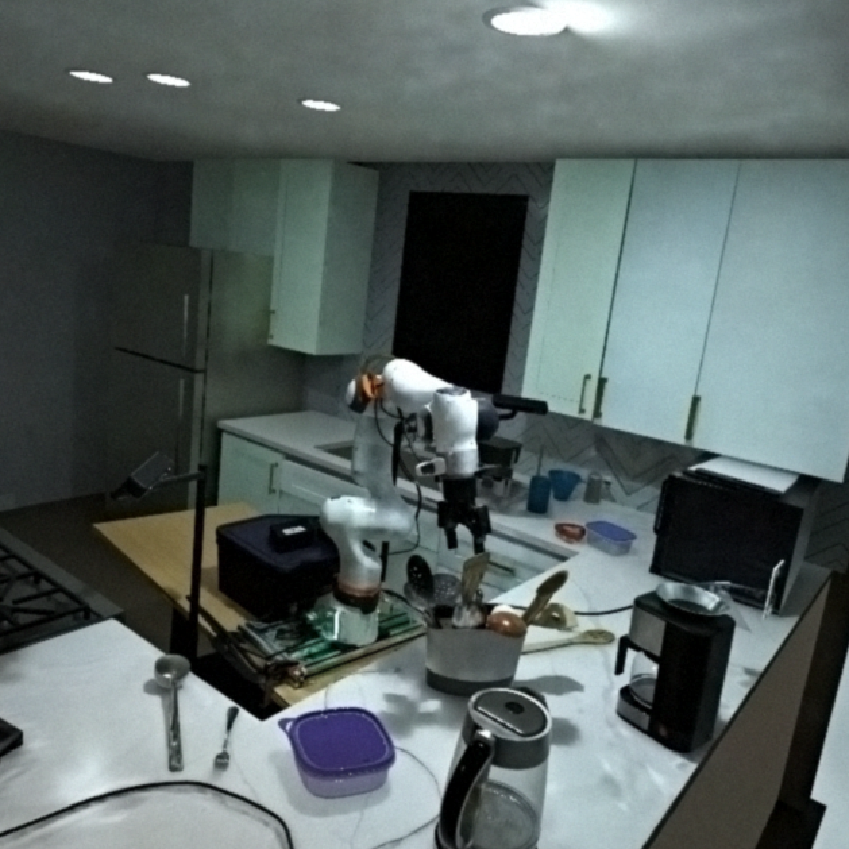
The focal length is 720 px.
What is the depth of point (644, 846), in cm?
115.2
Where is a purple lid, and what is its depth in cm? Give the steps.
Position in the image: (320, 749)
Edge pixels: (293, 749), (388, 733)
Size in the image = √((388 − 293)² + (749 − 733)²) = 96 px
Physical size ≈ 16.8 cm
Depth = focal length × physical size ÷ size in the image = 720 × 16.8 ÷ 96 = 126.0 cm
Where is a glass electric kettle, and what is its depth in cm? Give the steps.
Position in the image: (500, 834)
Edge pixels: (448, 775), (546, 787)
Size in the image = √((546 − 448)² + (787 − 775)²) = 99 px
Physical size ≈ 14.1 cm
Depth = focal length × physical size ÷ size in the image = 720 × 14.1 ÷ 99 = 102.5 cm
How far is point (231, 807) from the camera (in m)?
1.12
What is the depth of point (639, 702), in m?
1.46
